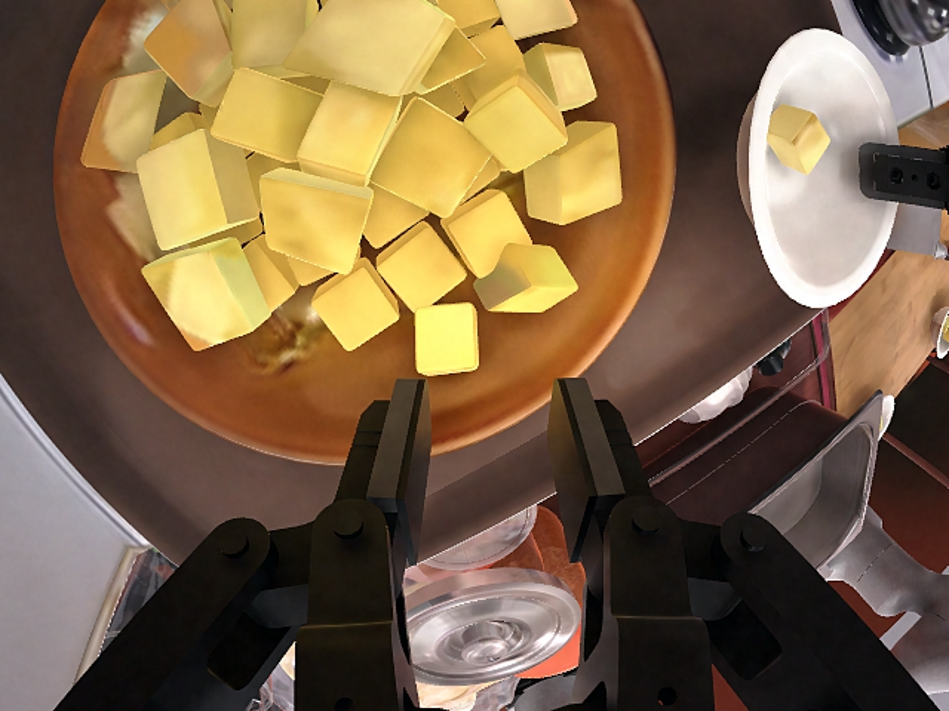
How far is the little bowl at (797, 215) from me, looking through this camera?
=> The distance from the camera to the little bowl at (797, 215) is 14.1 centimetres.
Teleop check — nudging the hand 2 centimetres forward, would it still be short of the potato cube at (436, 334)?
=> Yes.
Q: lateral offset of point (840, 125) from the end effector's fingertips.
=> The off-center distance of point (840, 125) from the gripper centerline is 13.7 centimetres right.
